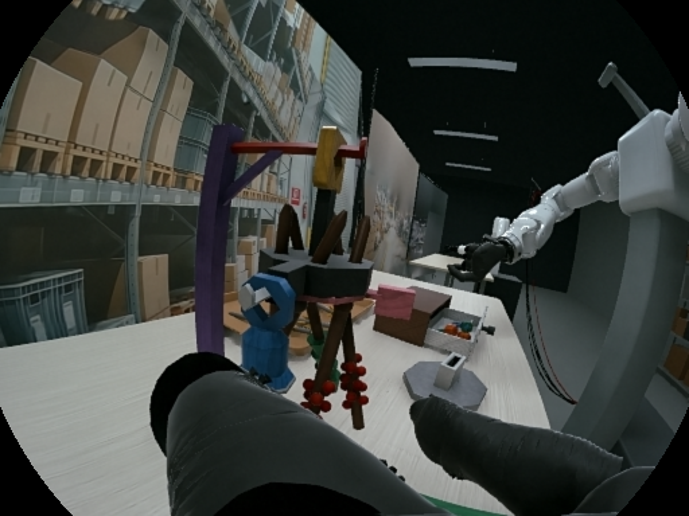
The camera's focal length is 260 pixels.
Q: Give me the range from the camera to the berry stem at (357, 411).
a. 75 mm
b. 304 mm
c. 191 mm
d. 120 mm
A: c
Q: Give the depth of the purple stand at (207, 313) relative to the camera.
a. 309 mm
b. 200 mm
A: b
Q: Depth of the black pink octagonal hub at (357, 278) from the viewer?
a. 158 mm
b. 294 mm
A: a
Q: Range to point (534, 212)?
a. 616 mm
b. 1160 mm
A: a
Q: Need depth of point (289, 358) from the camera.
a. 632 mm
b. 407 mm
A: b
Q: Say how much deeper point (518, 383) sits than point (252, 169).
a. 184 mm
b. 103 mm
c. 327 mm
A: a
